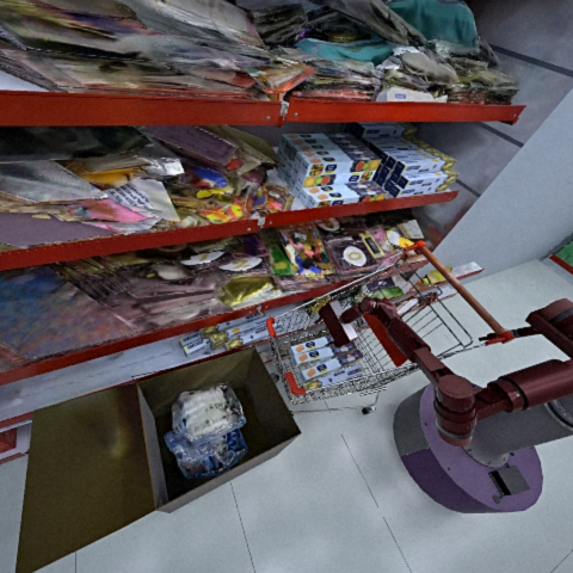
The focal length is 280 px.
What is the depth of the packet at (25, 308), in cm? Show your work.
True span ≈ 26.7 cm
Edges: (5, 342), (50, 268)
Apparent span = √((50 - 5)² + (342 - 268)²) = 87 px
Depth = focal length × true span / apparent span = 280 × 26.7 / 87 = 85.9 cm
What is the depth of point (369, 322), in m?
1.34
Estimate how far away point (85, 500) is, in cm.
82.9
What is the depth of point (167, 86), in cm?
56.1
